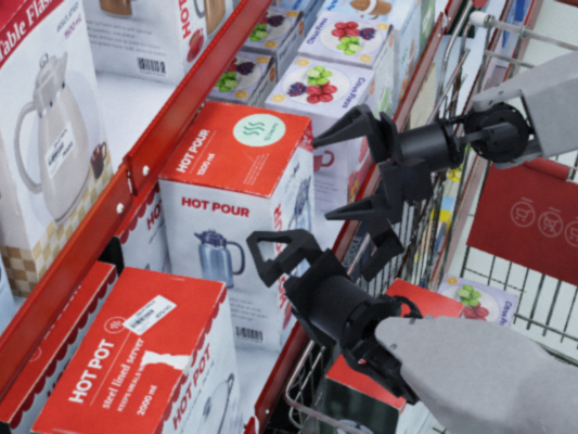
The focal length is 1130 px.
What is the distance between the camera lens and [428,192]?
1240 mm

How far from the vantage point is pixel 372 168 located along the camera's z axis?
153.3 centimetres

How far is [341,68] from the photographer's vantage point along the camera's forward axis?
1.479 metres

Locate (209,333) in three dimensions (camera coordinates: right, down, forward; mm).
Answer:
(-75, 111, 1071)

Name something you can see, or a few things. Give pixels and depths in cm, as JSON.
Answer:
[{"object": "fruit press box", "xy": [370, 38], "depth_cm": 152.9}]

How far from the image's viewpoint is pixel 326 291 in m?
1.119

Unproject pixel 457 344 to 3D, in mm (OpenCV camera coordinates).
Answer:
(147, 111, 981)

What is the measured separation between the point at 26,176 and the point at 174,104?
27.4 cm

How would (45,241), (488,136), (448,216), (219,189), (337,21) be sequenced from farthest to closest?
(448,216), (337,21), (488,136), (219,189), (45,241)

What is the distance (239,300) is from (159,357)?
0.263m

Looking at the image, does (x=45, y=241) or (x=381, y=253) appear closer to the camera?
(x=45, y=241)

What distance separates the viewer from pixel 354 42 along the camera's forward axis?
59.83 inches

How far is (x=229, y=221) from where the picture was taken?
1205 millimetres

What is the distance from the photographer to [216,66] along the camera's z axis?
1.218 metres

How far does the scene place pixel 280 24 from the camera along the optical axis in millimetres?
1558

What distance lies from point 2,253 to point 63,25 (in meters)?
0.191

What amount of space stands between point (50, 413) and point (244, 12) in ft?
1.692

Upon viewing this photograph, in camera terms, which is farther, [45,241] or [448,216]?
[448,216]
